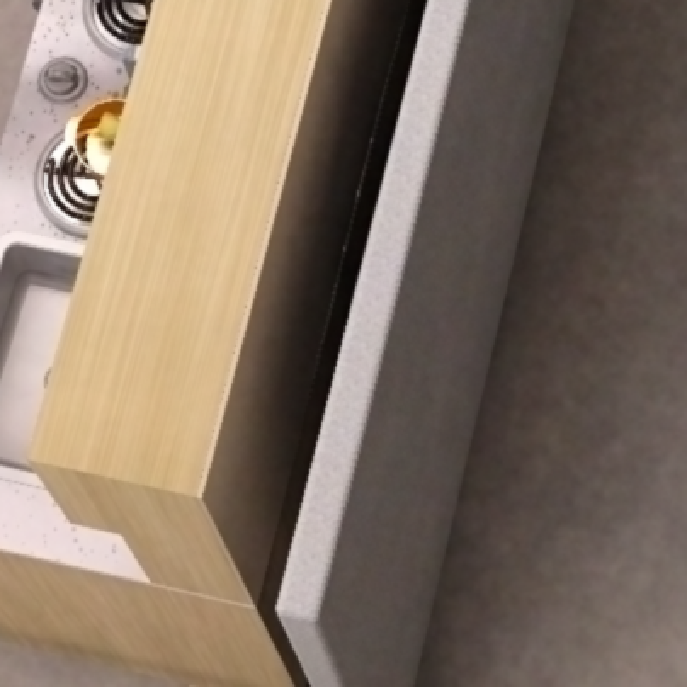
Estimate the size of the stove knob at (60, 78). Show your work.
Actual size: about 3.6 cm
Edge pixels: (44, 78), (77, 78)
Size in pixels = 77 - 44 = 33 px
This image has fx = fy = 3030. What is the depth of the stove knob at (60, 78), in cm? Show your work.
Distance from the camera = focal length * actual size / size in pixels = 3030 * 3.6 / 33 = 330.5 cm
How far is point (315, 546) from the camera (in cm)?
261.9
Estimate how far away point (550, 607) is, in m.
3.616
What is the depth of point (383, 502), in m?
2.888
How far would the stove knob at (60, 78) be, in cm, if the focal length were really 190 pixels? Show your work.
Distance from the camera = focal length * actual size / size in pixels = 190 * 3.6 / 33 = 20.7 cm
